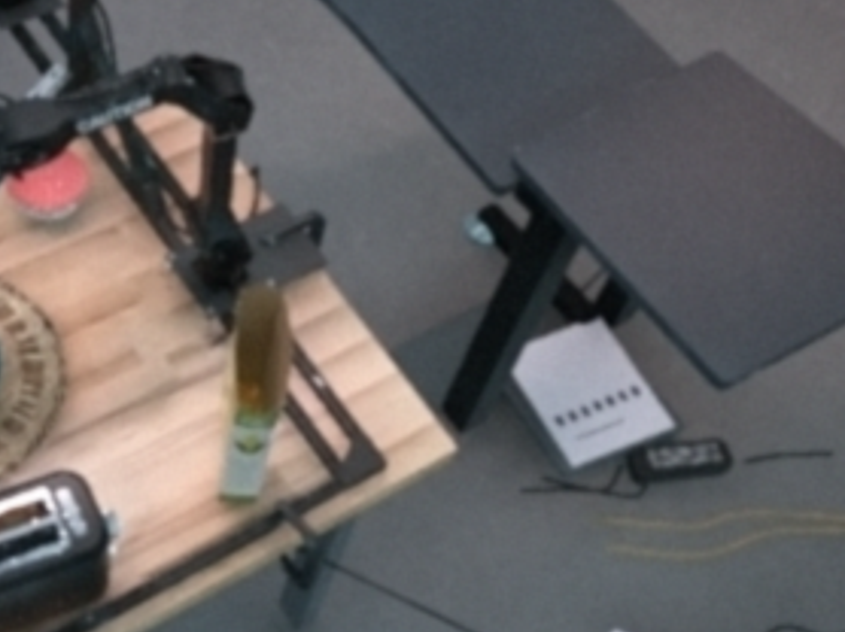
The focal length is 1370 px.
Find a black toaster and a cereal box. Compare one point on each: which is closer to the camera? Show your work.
Black toaster: at (77, 569), depth ≈ 164.2 cm
Cereal box: at (269, 357), depth ≈ 184.0 cm
Comparison: 164.2 < 184.0
Closer: black toaster
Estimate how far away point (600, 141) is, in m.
2.271
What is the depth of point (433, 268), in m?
3.102
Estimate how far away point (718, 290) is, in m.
2.167
